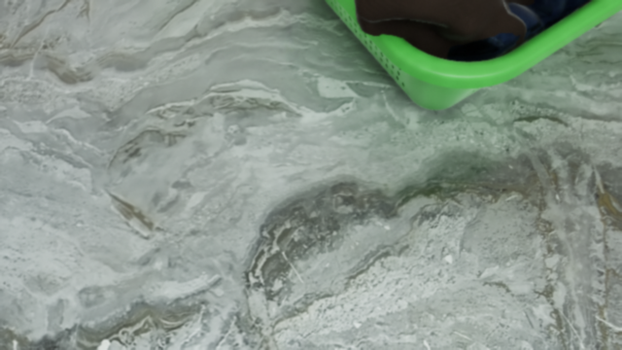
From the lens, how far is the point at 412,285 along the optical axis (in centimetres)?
30.3

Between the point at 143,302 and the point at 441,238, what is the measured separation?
211 millimetres

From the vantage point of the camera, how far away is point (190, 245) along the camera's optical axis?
0.325 metres

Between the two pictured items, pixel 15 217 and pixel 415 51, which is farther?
pixel 15 217

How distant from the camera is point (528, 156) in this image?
33.5 centimetres

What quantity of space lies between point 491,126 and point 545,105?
0.048m

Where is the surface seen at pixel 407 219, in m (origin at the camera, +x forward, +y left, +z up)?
(0.322, -0.069, -0.032)

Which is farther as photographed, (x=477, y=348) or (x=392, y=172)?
(x=392, y=172)

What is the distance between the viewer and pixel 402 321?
294 millimetres

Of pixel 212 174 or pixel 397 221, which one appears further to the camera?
pixel 212 174

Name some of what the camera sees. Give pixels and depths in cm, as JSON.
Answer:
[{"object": "green basket", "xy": [443, 78], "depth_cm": 25.3}]

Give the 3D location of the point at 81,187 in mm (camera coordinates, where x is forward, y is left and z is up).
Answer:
(350, 178, -9)

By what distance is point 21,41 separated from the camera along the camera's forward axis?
41.7cm

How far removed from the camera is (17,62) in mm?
407

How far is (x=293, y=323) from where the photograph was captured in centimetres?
29.8

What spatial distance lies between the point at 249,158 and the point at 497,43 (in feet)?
0.624

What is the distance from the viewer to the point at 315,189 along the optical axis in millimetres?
336

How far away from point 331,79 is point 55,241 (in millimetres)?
246
